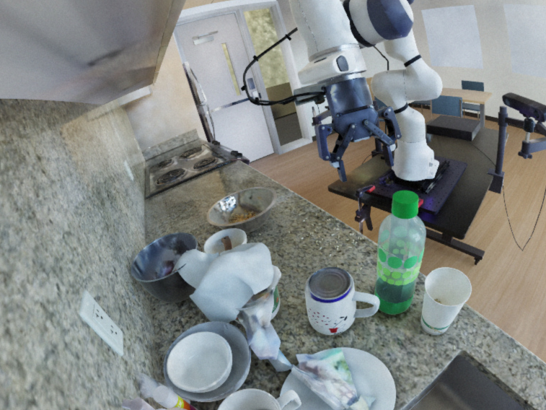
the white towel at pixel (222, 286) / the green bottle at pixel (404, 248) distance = 32 centimetres.
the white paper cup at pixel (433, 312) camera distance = 36 centimetres.
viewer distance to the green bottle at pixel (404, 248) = 36 centimetres.
